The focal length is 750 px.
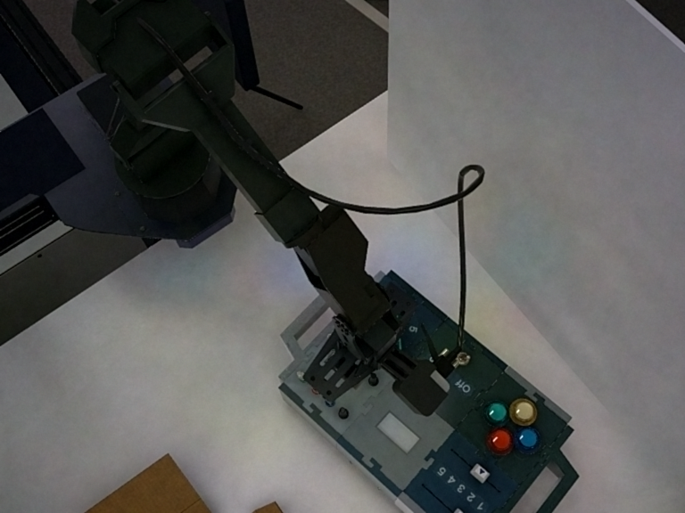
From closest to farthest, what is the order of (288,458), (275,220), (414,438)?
(275,220) < (414,438) < (288,458)

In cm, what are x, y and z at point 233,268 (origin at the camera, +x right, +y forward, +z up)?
(-16.1, 110.9, -1.8)

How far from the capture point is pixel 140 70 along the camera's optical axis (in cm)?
60.7

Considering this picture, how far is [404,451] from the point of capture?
926 mm

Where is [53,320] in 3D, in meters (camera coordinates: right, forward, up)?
(-0.415, 1.082, -0.092)

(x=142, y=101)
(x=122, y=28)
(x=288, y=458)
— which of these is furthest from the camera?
(x=288, y=458)

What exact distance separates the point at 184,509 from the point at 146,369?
207mm

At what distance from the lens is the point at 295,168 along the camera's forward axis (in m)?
1.172

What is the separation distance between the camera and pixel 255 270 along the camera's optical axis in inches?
43.58

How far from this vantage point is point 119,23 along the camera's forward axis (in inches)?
24.17

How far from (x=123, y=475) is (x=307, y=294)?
0.349m

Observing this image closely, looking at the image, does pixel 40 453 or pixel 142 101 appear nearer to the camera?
pixel 142 101

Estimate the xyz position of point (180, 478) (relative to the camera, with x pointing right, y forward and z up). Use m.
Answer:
(-0.204, 0.945, -0.280)

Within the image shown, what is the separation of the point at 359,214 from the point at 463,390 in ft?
1.068

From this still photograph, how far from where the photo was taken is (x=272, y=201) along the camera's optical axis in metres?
0.675

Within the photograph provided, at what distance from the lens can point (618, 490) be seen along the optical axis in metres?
0.980

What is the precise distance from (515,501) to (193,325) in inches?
19.47

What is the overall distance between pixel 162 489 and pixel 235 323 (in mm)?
248

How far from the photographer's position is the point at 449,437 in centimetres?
93.0

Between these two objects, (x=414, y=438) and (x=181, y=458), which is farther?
(x=181, y=458)

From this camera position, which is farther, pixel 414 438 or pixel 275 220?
pixel 414 438

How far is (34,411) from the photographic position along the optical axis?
103.1cm

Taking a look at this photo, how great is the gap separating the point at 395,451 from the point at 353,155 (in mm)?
476
